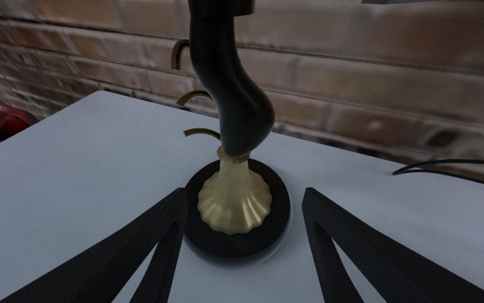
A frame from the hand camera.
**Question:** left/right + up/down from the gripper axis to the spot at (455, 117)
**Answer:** 27.2 centimetres right and 1.2 centimetres down.

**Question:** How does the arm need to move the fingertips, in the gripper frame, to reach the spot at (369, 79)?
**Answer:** 16.6 centimetres right, 2.9 centimetres up and 17.8 centimetres forward.

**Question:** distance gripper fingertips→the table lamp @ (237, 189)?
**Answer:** 7.8 centimetres.

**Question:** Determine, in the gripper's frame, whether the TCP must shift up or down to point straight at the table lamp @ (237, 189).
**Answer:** Down.

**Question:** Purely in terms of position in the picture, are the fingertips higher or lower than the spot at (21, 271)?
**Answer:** Higher.

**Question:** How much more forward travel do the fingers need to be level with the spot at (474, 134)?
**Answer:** 14.1 centimetres.

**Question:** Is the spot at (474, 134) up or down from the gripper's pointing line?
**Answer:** Down.

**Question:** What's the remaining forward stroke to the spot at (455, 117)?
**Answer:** 14.7 centimetres.

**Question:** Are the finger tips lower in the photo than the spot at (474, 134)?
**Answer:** Yes.

